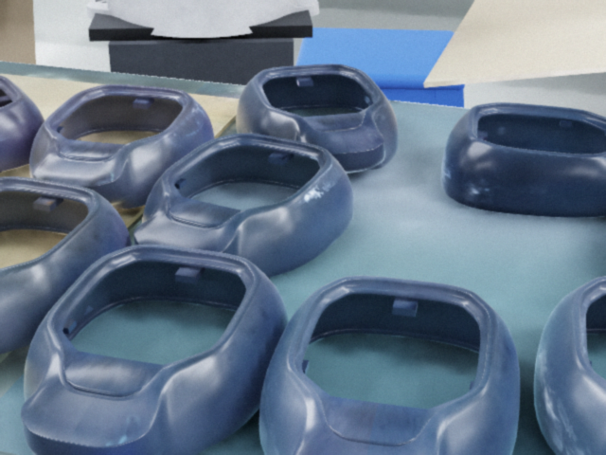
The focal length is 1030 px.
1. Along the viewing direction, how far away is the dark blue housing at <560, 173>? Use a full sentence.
The dark blue housing at <560, 173> sits 20 inches from the camera.
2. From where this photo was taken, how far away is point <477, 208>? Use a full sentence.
Point <477, 208> lies at roughly 20 inches from the camera.
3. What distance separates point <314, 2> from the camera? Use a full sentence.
The camera depth at point <314, 2> is 33 inches.
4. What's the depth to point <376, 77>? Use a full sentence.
The distance from the camera to point <376, 77> is 65 inches.
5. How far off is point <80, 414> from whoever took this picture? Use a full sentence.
Point <80, 414> is at a depth of 13 inches.
